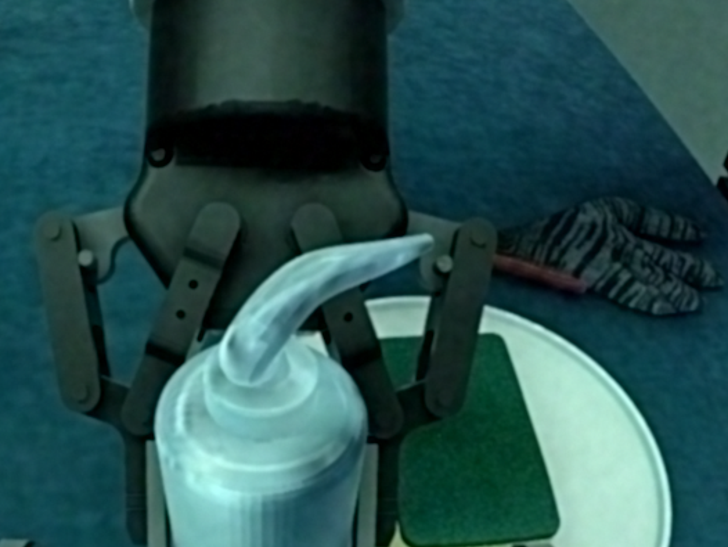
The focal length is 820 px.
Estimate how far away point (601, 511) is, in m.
0.337
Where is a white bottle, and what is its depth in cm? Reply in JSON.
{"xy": [273, 514], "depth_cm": 19.3}
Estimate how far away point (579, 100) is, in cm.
57.9
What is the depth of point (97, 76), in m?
0.583
